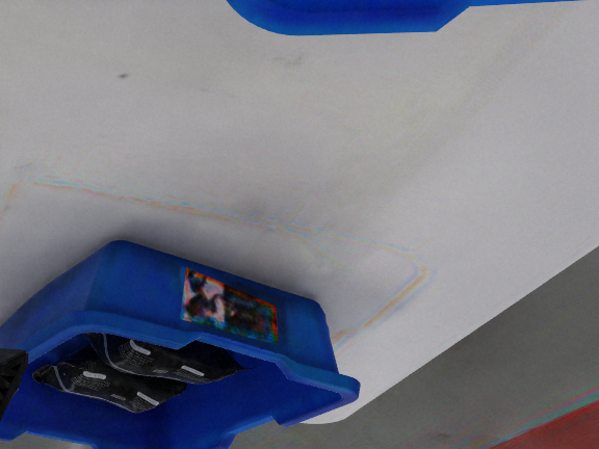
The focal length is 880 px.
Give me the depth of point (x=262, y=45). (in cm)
The depth is 43.3 cm.
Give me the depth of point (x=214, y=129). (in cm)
The depth is 49.8 cm.
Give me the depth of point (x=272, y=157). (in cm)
The depth is 52.2 cm.
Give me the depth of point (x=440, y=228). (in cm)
The depth is 59.4 cm.
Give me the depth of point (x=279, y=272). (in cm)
The depth is 66.2 cm.
